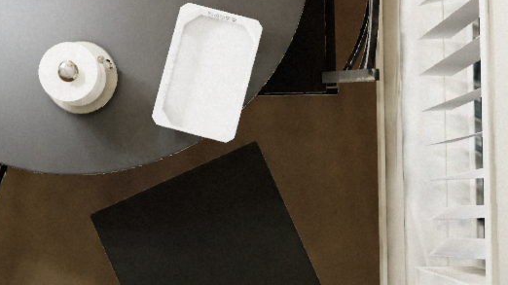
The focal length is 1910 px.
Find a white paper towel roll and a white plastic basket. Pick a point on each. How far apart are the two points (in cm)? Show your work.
White paper towel roll: pixel (61, 90), depth ≈ 415.5 cm
White plastic basket: pixel (226, 62), depth ≈ 442.6 cm
Difference in the image plane ≈ 37.4 cm
Depth difference = 442.6 − 415.5 = 27.1 cm
Total distance = √(difference in the image plane² + depth difference²) = √(37.4² + 27.1²) = 46.2 cm
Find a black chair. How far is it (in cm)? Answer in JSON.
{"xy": [312, 44], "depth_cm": 473.3}
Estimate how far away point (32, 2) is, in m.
4.47
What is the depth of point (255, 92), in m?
4.42
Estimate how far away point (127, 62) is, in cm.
444.2
